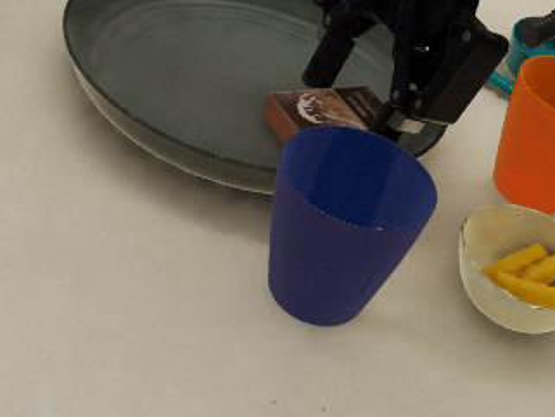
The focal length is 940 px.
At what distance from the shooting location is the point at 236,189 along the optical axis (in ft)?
1.776

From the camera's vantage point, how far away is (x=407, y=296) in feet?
1.665

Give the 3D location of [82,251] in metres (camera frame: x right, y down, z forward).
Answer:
(-0.098, 0.021, 0.474)

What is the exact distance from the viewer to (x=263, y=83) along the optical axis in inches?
24.45

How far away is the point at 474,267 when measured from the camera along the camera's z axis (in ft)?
1.573

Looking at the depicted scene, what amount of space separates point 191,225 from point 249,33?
20.9 cm

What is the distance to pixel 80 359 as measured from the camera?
1.392 ft

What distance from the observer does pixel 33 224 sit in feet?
1.578

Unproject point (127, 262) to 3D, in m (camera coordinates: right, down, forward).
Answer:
(-0.076, 0.027, 0.477)

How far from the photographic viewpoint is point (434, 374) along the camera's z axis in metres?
0.469

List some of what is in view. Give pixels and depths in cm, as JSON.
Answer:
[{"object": "blue cup", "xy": [388, 184], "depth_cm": 47.9}]

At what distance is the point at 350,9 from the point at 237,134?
101 millimetres

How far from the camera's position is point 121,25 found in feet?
2.068
